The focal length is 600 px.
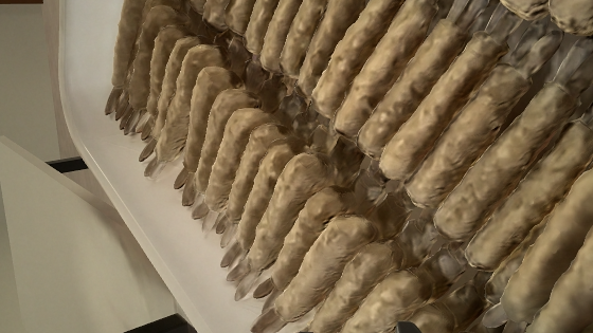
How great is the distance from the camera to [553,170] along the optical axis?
20.4cm

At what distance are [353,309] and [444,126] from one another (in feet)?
0.303

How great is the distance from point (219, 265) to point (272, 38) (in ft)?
0.428

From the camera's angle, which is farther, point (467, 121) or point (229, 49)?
point (229, 49)

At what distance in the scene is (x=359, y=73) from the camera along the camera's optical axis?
0.855 ft

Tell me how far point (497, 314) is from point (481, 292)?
27mm

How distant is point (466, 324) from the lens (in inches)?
9.76

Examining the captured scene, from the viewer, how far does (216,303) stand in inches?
12.50

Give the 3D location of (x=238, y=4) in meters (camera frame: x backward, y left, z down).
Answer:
(-0.324, 0.031, -0.087)

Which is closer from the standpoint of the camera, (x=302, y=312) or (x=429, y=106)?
(x=429, y=106)

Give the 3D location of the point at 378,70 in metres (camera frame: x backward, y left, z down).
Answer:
(-0.252, -0.035, -0.041)

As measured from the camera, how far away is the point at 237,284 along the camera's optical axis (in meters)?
0.331

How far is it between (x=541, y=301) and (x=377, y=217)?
9.1 cm

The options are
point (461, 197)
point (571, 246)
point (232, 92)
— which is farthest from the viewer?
point (232, 92)

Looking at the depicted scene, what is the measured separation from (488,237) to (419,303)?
42 mm

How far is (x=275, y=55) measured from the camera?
308mm

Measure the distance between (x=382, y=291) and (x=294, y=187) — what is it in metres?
0.065

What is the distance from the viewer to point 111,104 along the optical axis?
41.6 centimetres

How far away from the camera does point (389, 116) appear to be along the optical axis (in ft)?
0.817

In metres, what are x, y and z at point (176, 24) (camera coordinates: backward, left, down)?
(-0.365, 0.073, -0.086)

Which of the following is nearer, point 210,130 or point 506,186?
point 506,186

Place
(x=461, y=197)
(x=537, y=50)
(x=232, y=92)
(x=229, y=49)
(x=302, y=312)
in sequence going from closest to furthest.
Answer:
(x=537, y=50)
(x=461, y=197)
(x=302, y=312)
(x=232, y=92)
(x=229, y=49)

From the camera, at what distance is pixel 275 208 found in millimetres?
288
